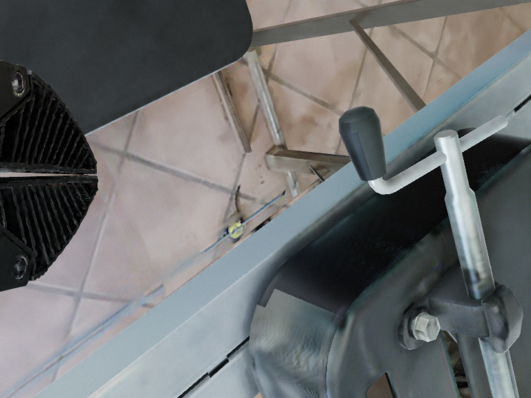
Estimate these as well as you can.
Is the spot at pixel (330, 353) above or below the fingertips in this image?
below
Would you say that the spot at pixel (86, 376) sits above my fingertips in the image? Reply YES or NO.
NO
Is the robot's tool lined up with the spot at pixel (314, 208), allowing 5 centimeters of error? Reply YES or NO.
NO
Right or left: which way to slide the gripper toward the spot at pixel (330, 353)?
right
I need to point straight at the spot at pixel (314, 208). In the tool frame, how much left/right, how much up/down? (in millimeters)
right: 75 millimeters / down: 19 millimeters
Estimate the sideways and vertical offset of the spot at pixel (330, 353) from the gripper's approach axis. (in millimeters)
right: 86 millimeters / down: 81 millimeters
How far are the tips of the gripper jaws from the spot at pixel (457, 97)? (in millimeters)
approximately 311 millimeters
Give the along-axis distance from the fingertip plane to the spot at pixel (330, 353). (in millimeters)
approximately 79 millimeters
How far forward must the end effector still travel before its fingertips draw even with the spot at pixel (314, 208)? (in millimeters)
approximately 158 millimeters
